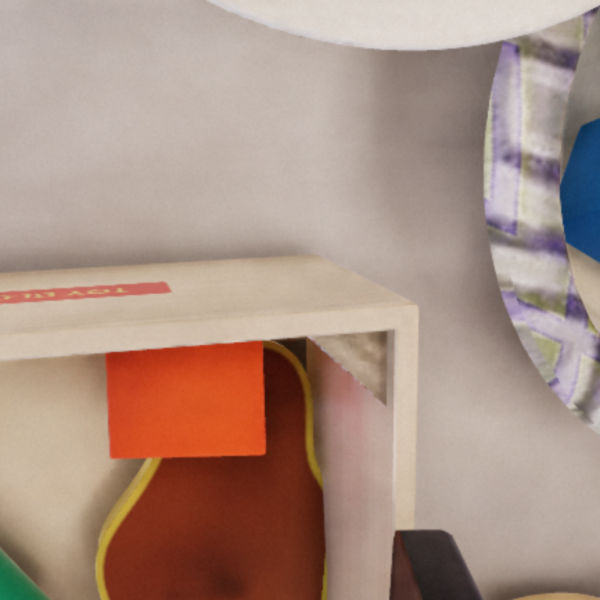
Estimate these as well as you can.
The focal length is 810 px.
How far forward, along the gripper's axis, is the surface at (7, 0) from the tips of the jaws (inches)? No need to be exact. 4in
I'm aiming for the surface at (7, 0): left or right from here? left
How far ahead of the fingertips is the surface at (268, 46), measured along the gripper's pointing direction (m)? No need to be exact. 0.10m
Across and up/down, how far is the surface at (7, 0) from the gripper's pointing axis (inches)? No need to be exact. 2in to the left, then 3in up
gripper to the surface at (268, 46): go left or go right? right
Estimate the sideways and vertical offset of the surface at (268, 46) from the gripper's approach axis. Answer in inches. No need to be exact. 1in to the right, then 3in up
